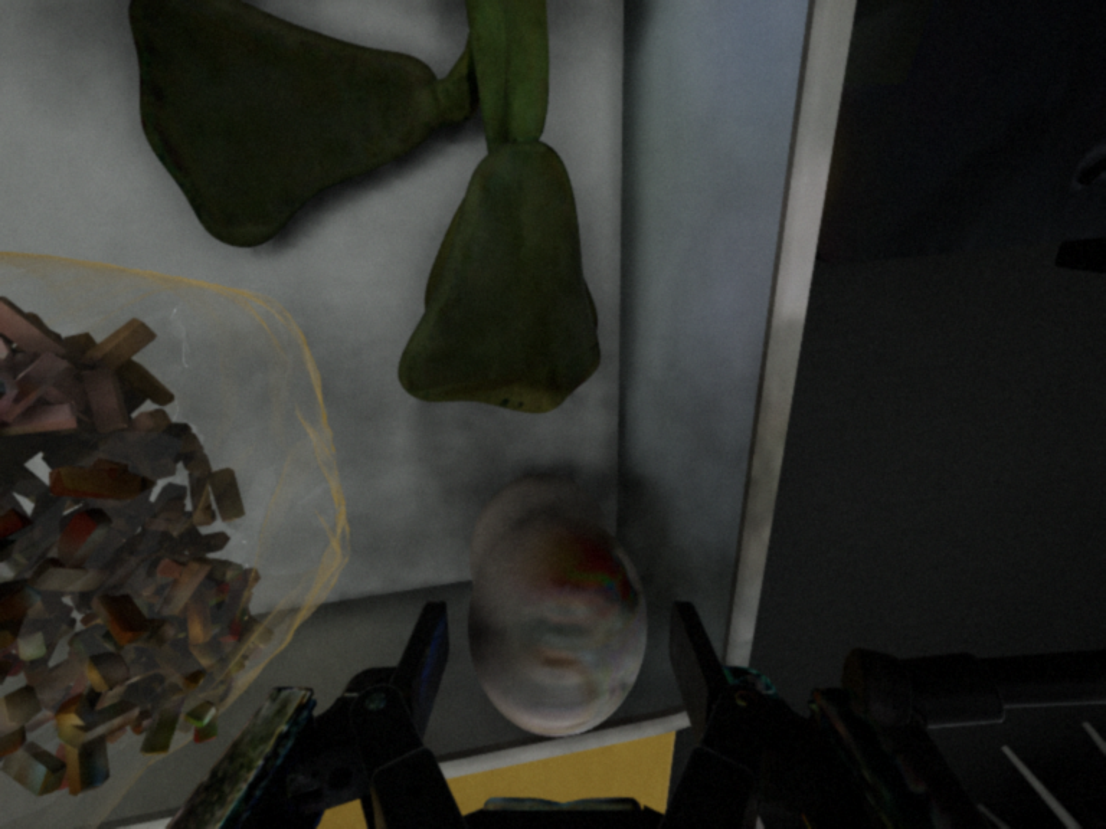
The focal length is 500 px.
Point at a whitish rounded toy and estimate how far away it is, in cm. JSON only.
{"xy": [576, 606], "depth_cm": 14.5}
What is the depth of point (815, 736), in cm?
11.1
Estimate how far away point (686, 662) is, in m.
0.144
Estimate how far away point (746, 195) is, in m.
0.127
